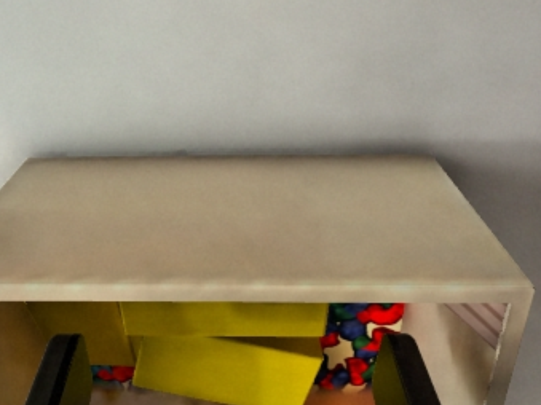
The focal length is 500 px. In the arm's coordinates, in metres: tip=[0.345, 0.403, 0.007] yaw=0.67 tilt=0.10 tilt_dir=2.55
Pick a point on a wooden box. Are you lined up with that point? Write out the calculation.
Wooden box: at (393, 200)
Where the gripper would land: (231, 297)
Error right in the image: about 0.043 m
Error up in the image: about 0.027 m
Image right, in the arm's axes = (cos(yaw), sin(yaw)) = (cos(0.67), sin(0.67)) = (0.784, 0.621)
Image up, in the arm's axes = (-sin(yaw), cos(yaw)) = (-0.621, 0.784)
Move = error right * image right + error up * image up = 0.043 * (0.784, 0.621) + 0.027 * (-0.621, 0.784) = (0.017, 0.048) m
Goal = tip + move = (0.345, 0.403) + (0.017, 0.048) = (0.362, 0.451) m
Length of the move = sqrt(0.017^2 + 0.048^2) = 0.051 m
Lined up (within 0.02 m)? 0.051 >= 0.02, so no
